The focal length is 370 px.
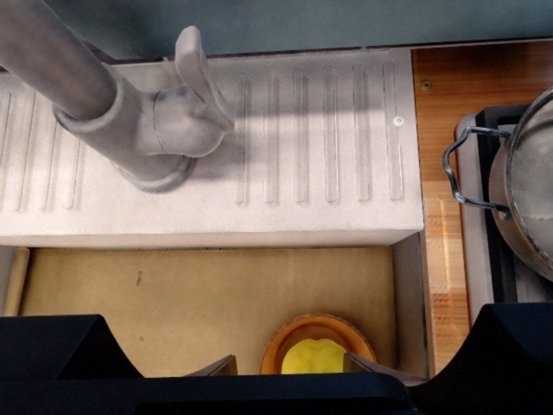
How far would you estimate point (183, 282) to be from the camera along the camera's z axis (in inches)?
12.34

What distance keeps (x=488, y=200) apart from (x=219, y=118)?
0.469 feet

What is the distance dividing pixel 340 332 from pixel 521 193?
6.50 inches

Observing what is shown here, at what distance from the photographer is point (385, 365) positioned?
28.0cm

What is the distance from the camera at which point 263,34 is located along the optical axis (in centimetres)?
17.2

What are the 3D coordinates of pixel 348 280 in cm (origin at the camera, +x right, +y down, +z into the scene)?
(5.8, 5.8, 29.7)

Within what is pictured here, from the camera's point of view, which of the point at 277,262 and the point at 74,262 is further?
the point at 74,262

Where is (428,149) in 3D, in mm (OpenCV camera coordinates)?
(89, -34, 217)

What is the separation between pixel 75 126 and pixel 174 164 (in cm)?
6.6

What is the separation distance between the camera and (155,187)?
22.4 centimetres

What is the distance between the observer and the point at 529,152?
0.591ft

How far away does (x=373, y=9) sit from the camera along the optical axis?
0.15 metres

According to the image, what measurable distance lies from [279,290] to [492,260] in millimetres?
162

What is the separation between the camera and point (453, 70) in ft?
0.74

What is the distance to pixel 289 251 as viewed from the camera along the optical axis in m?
0.31

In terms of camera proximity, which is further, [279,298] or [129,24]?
[279,298]

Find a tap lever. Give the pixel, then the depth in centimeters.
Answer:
(207, 118), 17.5 centimeters
